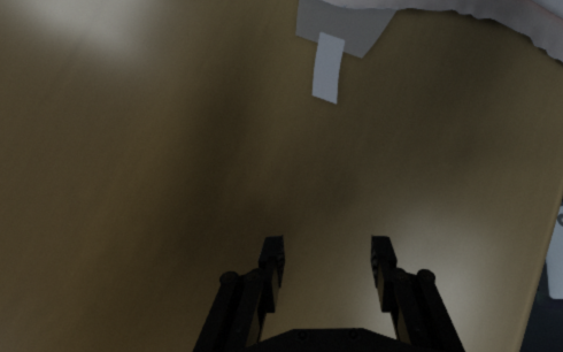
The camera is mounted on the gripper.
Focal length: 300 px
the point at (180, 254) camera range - 9.8 in.
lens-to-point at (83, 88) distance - 10.7 in.
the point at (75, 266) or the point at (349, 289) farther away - The point at (75, 266).
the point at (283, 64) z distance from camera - 9.5 in.
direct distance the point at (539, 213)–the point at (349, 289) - 6.0 in.
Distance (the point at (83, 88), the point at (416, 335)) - 11.6 in.
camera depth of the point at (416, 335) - 4.0 in.
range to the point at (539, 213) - 8.0 in.
